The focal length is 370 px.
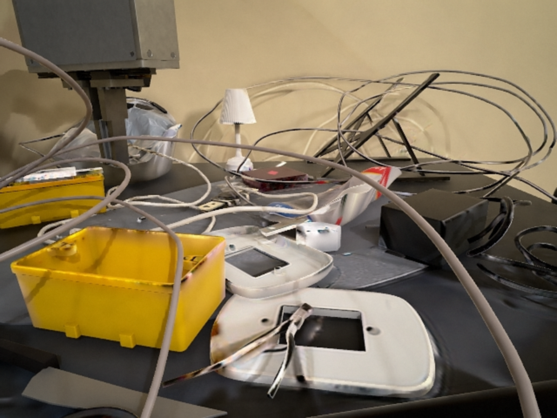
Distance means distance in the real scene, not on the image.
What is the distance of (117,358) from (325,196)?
294 millimetres

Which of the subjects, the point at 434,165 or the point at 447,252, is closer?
the point at 447,252

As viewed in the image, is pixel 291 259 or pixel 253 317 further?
pixel 291 259

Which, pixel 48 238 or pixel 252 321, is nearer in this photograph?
pixel 48 238

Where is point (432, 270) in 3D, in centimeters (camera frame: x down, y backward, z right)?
(4.7, -28.7, 11.8)

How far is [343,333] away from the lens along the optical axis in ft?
0.706

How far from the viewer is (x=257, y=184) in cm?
50.2

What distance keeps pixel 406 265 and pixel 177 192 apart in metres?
0.336

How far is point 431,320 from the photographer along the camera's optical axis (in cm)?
22.5

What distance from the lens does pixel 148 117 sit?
2.124ft

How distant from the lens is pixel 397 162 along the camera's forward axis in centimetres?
69.4

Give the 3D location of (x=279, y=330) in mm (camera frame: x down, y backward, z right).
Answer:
(66, -204, 1)

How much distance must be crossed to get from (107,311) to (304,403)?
0.369 feet

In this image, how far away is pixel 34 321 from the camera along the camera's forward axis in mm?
219

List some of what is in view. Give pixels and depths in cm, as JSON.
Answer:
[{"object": "white cover plate", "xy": [311, 261], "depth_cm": 29.8}, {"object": "black folding stand", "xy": [384, 122], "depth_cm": 52.2}, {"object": "grey wire coil", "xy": [506, 351], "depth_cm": 8.5}]

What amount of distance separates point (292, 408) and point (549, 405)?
0.099 m

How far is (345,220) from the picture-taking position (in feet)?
1.182

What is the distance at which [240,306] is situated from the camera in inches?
9.16
